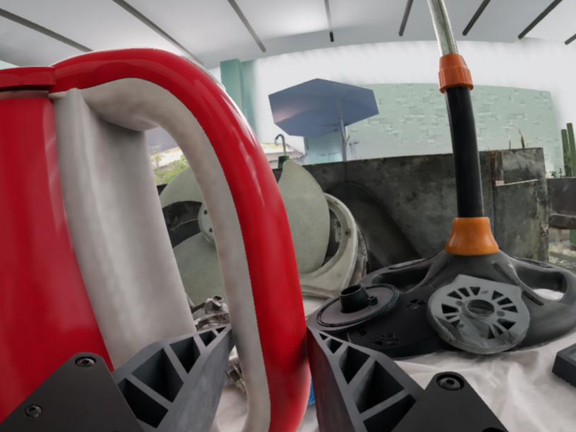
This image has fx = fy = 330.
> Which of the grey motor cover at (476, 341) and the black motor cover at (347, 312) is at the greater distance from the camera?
The black motor cover.
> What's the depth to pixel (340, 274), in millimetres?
558 mm.
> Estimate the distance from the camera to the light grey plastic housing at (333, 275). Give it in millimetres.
561 mm.
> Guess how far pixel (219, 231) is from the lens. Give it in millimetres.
98 mm.
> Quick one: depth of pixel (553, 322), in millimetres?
280 mm.
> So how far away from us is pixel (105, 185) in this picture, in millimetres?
105 mm.
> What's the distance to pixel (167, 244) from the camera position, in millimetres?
134 mm.
